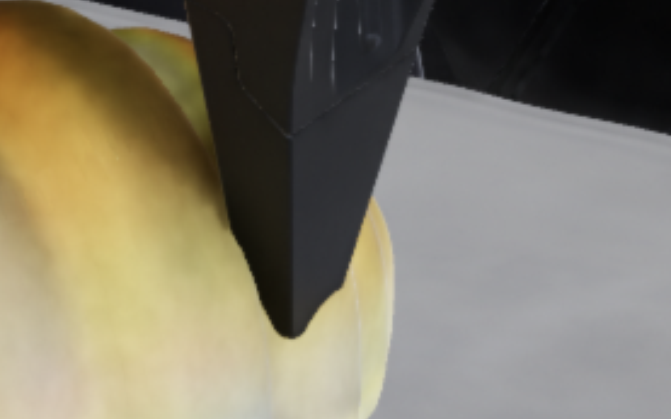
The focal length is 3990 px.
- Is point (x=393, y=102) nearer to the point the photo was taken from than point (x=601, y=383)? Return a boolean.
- True
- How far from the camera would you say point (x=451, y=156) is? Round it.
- It's 80cm away.
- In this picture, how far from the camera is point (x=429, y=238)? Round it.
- Close to 75cm.
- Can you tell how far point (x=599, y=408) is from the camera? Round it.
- The camera is 67cm from point (x=599, y=408).
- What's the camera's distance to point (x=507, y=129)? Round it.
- Its depth is about 82cm.
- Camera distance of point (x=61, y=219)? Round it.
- Estimated at 45cm.
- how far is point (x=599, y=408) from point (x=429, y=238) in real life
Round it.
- Approximately 9cm.
